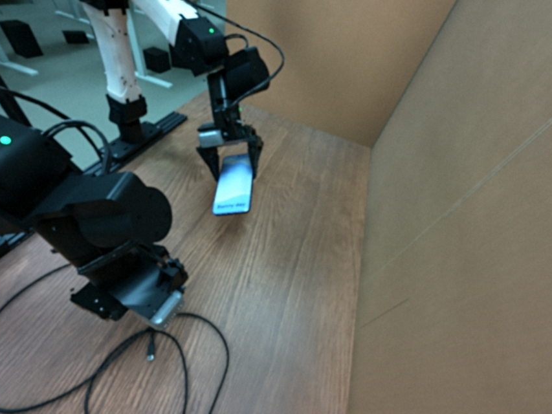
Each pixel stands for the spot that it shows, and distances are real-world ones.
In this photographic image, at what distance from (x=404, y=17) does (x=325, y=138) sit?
1.502ft

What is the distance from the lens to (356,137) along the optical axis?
1029 mm

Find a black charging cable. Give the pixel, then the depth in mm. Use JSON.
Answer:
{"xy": [93, 378], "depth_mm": 386}

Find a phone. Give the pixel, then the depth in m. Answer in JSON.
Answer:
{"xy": [237, 201], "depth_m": 0.460}

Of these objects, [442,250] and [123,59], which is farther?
[123,59]

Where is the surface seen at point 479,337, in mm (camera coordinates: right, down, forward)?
(200, 128, 226)

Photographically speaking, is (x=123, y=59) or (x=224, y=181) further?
(x=123, y=59)

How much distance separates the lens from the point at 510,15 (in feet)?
1.248

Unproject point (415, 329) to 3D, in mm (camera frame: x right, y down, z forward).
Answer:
(193, 170, 322)

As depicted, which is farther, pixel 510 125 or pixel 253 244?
pixel 253 244

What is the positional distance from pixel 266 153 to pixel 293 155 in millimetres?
106

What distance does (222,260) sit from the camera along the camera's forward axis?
1.852 ft

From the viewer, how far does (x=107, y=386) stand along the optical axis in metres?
0.385

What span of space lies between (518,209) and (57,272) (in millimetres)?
748

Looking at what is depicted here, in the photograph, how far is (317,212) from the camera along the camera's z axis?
2.374 feet

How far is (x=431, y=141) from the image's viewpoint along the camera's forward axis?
0.490 meters

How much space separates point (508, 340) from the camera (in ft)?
0.655

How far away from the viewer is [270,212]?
2.262ft

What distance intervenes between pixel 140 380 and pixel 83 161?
1797 millimetres
